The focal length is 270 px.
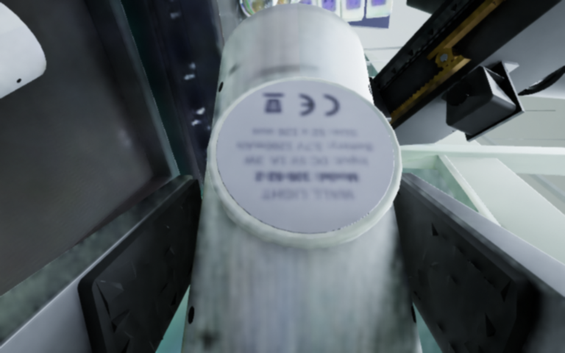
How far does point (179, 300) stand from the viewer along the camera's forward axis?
0.203 feet

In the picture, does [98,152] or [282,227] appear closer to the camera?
[282,227]

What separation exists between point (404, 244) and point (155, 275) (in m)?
0.06

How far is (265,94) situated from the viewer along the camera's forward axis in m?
0.06

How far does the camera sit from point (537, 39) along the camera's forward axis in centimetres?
13.2

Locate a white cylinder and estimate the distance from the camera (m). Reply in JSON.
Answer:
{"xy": [324, 257], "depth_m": 0.047}

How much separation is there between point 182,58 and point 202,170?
15.3 centimetres

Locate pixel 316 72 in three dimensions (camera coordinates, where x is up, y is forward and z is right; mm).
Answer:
(26, 66, 8)

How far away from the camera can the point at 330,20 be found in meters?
0.08

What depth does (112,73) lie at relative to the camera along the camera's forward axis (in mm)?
277

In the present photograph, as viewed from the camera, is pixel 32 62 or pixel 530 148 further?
pixel 530 148

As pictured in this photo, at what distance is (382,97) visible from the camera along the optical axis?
0.19 m

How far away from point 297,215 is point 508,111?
5.40 inches

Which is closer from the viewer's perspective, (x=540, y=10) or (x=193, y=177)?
(x=540, y=10)

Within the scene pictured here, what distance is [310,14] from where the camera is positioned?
76mm

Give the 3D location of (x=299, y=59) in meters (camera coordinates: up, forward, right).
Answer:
(0.029, 0.067, 0.004)

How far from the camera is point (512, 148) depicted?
1.634ft
